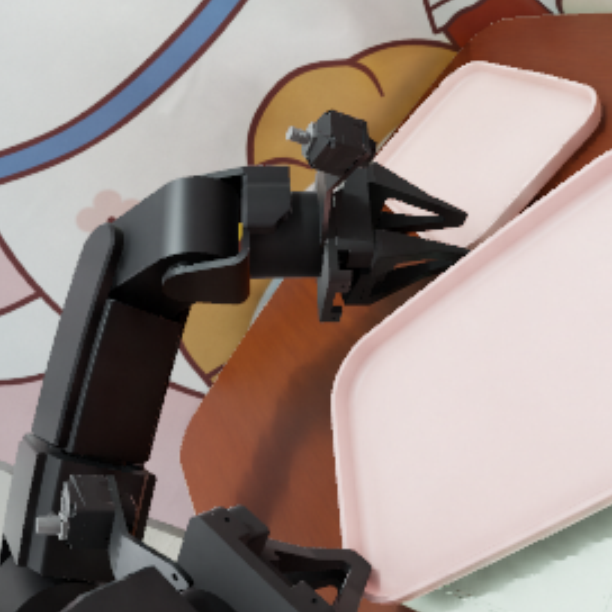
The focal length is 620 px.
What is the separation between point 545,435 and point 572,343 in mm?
45

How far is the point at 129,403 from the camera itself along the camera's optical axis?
0.401m

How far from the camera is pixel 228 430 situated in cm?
59.8

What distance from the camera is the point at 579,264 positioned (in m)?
0.284

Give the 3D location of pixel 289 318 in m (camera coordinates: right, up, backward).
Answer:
(-0.016, -0.012, -0.615)

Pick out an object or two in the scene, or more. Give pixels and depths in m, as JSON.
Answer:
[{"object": "pink tray", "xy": [601, 334], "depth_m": 0.252}]

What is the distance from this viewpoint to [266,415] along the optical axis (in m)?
0.551

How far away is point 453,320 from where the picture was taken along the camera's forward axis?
339 mm

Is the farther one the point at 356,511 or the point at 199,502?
the point at 199,502

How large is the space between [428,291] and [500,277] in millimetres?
43

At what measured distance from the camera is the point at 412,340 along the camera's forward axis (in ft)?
1.177

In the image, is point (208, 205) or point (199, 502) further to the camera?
point (199, 502)

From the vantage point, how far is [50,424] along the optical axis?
379 millimetres

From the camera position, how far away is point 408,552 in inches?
10.93

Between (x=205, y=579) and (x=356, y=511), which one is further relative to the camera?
(x=356, y=511)

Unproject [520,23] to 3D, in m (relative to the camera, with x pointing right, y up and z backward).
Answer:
(0.205, 0.302, -0.579)

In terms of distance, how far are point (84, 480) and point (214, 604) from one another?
0.307 ft

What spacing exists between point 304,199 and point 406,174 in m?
0.216
